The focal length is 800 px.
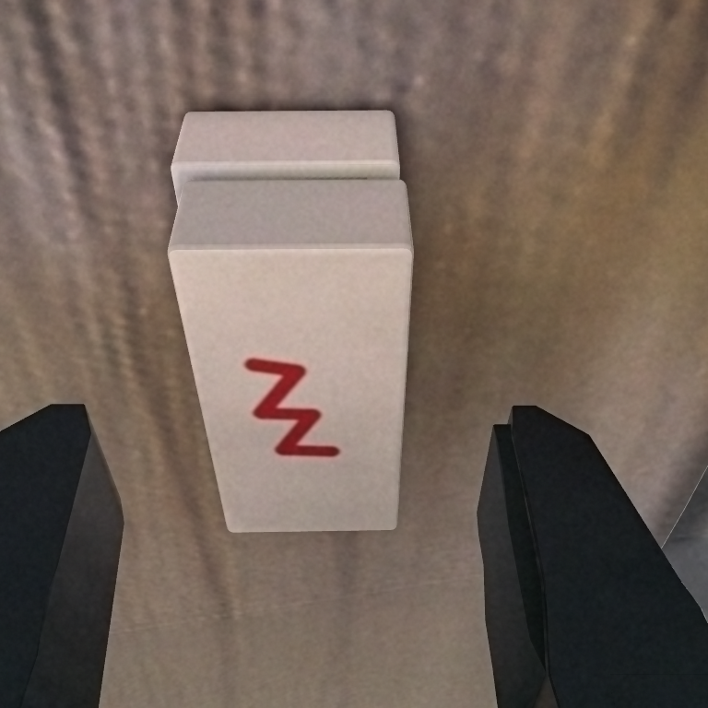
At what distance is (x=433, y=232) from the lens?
0.130 m

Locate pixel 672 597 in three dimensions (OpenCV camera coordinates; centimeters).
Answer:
(3.2, 2.5, 8.2)

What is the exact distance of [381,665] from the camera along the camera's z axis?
242 mm

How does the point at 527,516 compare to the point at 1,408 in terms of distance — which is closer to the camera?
the point at 527,516

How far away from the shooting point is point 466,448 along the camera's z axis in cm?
16.9

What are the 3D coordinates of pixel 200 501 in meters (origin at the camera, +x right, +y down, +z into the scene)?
(-0.035, 0.033, 0.181)

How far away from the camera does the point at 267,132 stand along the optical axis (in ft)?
0.357

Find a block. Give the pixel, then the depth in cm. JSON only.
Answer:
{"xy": [308, 373], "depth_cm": 10.8}

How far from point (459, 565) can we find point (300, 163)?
0.130 metres

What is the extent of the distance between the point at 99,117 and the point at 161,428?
6.9 centimetres

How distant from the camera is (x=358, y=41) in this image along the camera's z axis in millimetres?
107

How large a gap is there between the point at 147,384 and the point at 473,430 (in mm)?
66

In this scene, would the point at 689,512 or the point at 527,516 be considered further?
the point at 689,512

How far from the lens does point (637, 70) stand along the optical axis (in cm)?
11.1

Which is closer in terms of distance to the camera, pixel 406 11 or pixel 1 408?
pixel 406 11

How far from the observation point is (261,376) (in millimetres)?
108

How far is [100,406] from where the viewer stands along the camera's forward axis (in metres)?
0.158

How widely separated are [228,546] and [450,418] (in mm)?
68
